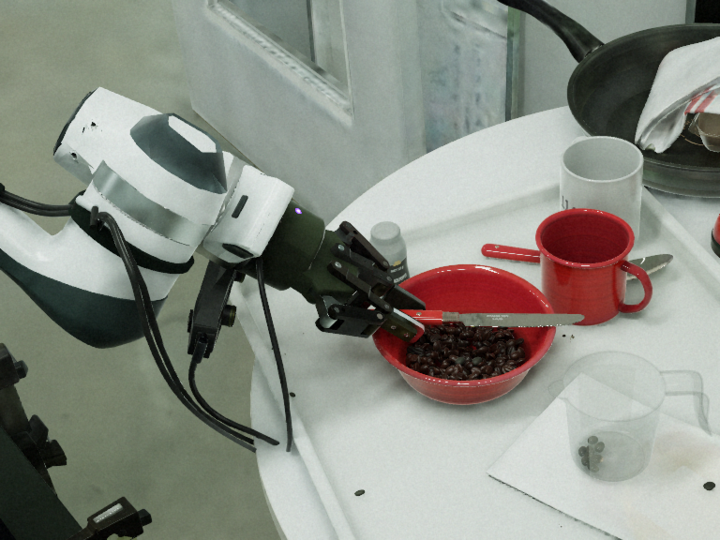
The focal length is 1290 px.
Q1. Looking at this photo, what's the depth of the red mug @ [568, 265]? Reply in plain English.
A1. Seen from the camera, the red mug @ [568, 265] lies at a depth of 117 cm.

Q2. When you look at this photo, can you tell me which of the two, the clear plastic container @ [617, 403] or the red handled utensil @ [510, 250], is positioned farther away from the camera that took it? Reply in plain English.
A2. Of the clear plastic container @ [617, 403] and the red handled utensil @ [510, 250], the one farther from the camera is the red handled utensil.

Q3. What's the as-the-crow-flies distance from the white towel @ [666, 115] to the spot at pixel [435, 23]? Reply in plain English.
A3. The white towel @ [666, 115] and the spot at pixel [435, 23] sit about 96 cm from each other.

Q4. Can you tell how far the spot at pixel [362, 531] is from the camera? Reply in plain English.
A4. The spot at pixel [362, 531] appears at a camera distance of 106 cm.

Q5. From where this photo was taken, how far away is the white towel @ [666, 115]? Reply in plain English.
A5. Looking through the camera, the white towel @ [666, 115] is about 141 cm away.

